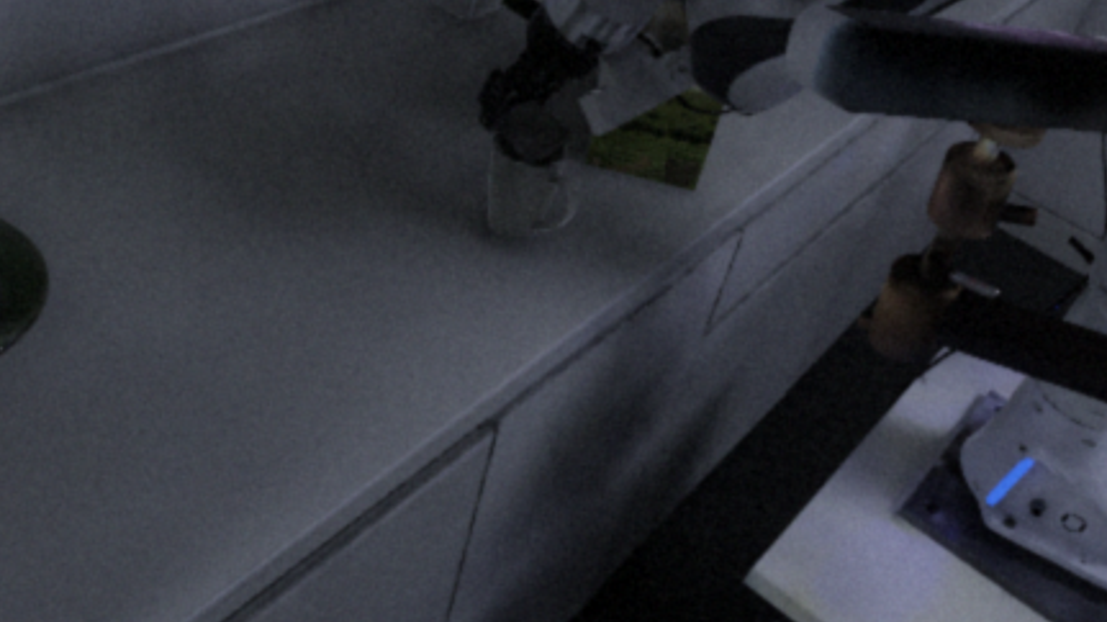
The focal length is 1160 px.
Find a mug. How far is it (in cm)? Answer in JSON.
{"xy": [530, 199], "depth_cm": 110.9}
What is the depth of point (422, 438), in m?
0.936
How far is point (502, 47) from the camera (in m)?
1.447
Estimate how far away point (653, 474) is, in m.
1.687
